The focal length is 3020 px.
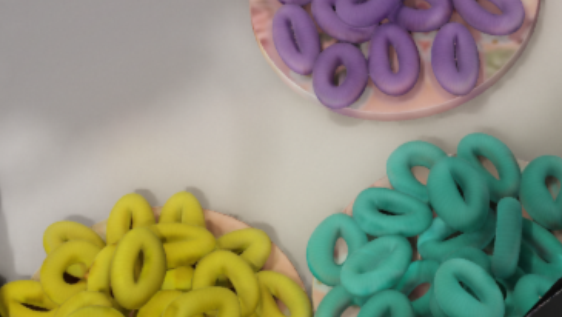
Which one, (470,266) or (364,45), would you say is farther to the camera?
(364,45)

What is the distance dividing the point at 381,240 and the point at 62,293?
0.105 meters

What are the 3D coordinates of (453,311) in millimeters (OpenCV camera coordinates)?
(55, 48, 956)

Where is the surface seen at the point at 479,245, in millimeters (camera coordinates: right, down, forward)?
(65, 28, 983)

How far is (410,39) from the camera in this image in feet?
3.363

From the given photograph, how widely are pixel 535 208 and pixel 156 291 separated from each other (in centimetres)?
12.7

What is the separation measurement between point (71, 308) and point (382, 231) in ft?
0.341

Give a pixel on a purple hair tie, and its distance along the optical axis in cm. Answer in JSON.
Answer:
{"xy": [495, 26], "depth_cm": 102.4}

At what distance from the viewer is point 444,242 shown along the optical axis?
3.224ft

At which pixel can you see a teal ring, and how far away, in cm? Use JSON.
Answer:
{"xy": [373, 263], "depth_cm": 97.8}

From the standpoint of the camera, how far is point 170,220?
3.272 ft

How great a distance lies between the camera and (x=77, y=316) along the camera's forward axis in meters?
0.958

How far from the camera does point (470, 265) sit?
96.0 centimetres

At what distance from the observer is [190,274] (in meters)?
0.982

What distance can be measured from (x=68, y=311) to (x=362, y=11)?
14.7 centimetres

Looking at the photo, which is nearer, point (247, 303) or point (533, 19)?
point (247, 303)

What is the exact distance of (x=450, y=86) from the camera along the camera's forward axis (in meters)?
1.015

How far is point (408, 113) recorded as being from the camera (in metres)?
1.019

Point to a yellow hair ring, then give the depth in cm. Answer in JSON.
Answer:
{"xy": [127, 263], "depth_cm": 96.9}
